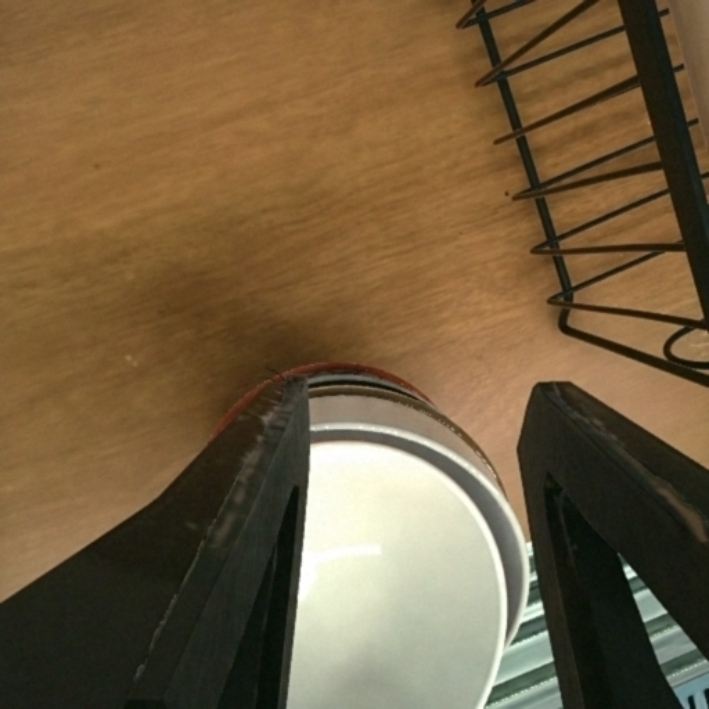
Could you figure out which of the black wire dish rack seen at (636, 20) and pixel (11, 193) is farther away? pixel (11, 193)
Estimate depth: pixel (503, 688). 0.382 m
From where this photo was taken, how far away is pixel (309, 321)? 0.327 m
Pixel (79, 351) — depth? 0.310 m
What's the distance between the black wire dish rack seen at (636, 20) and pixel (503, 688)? 0.349 m
